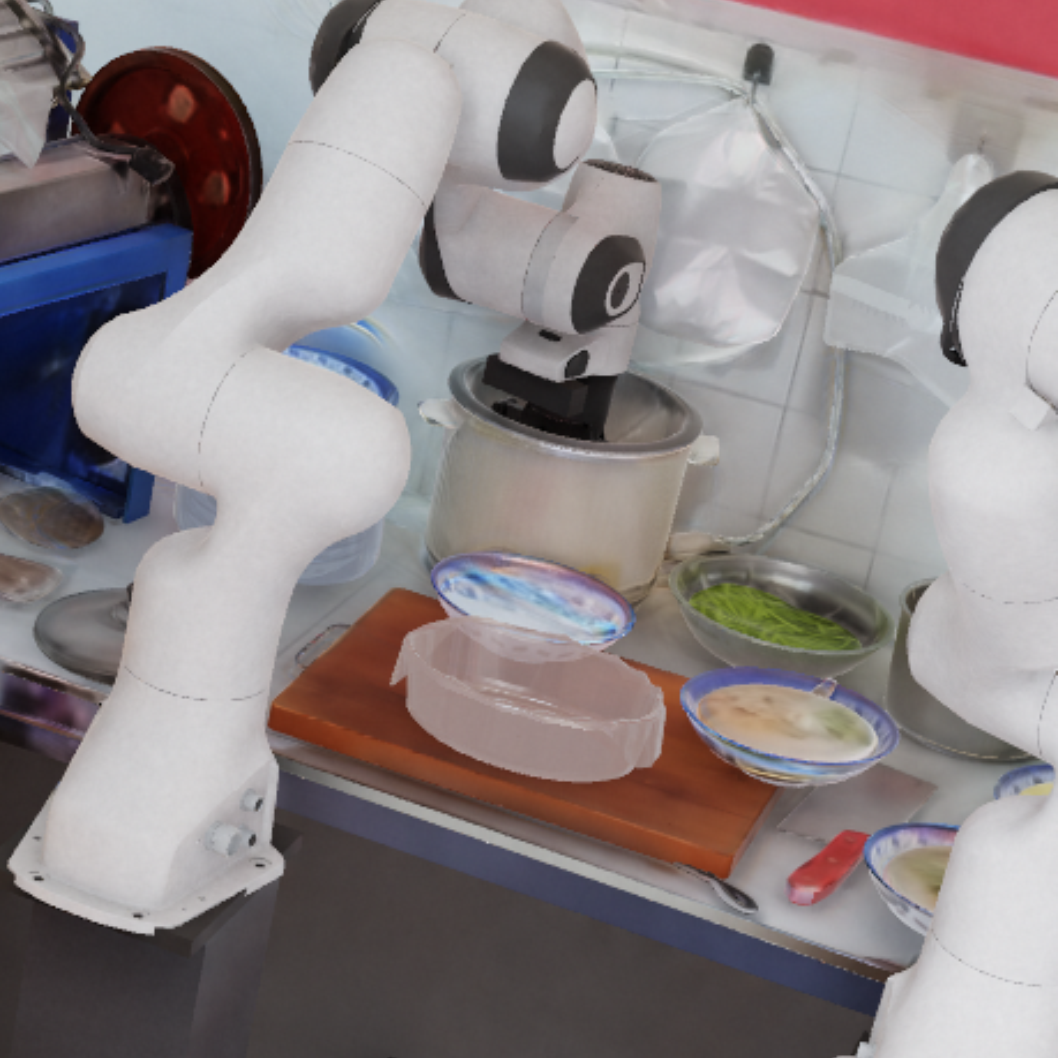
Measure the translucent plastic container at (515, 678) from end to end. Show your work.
Actual span ≈ 21.8 cm
Edge pixels: (394, 671), (663, 730)
Span in the image = √((663 − 394)² + (730 − 671)²) = 275 px
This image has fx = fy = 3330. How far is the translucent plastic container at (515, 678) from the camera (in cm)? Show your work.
Distance = focal length × actual span ÷ span in the image = 3330 × 21.8 ÷ 275 = 264.0 cm
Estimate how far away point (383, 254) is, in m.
2.328
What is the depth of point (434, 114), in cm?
233.9
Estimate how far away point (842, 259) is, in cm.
293.8
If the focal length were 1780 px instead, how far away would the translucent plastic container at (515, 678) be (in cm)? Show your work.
Distance = focal length × actual span ÷ span in the image = 1780 × 21.8 ÷ 275 = 141.1 cm
